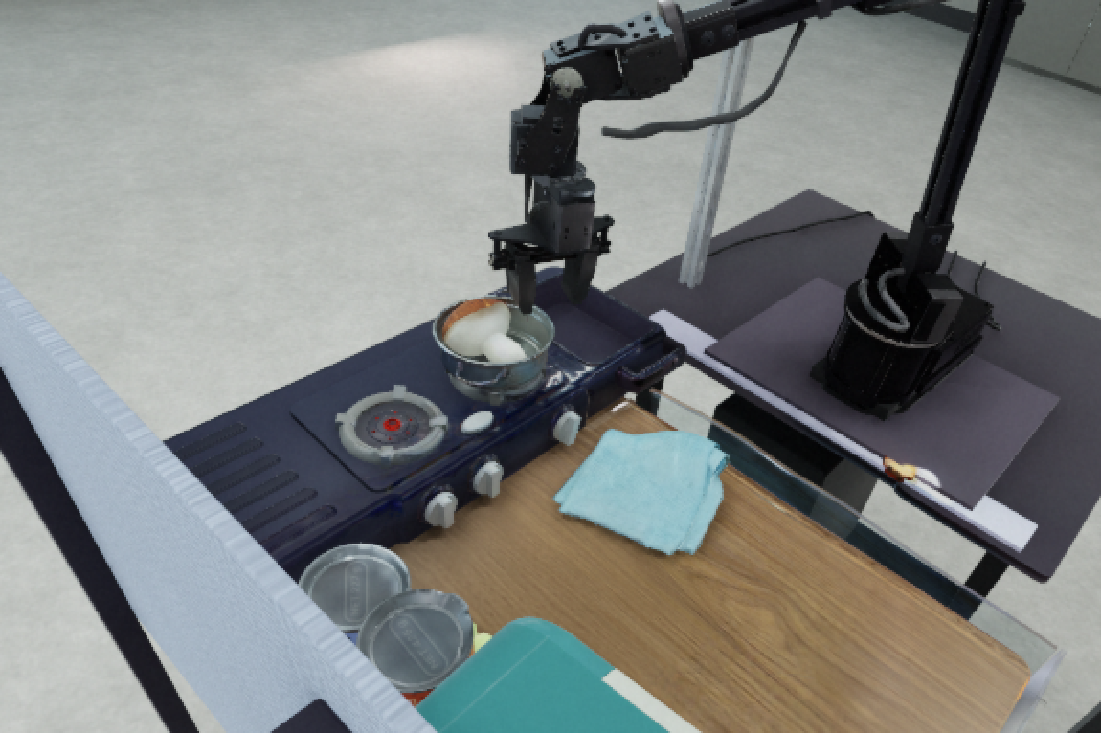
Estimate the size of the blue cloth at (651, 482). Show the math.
Real span ≈ 12.0 cm
Edges: (587, 456), (716, 509)
Span in the image = √((716 - 587)² + (509 - 456)²) = 139 px
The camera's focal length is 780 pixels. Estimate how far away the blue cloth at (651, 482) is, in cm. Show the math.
Distance = focal length · real span / span in the image = 780 · 12.0 / 139 = 67.3 cm
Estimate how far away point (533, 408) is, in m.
0.652
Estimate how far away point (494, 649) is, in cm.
36.4
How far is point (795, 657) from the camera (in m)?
0.557
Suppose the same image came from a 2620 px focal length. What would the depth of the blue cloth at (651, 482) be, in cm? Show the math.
Distance = focal length · real span / span in the image = 2620 · 12.0 / 139 = 226.2 cm
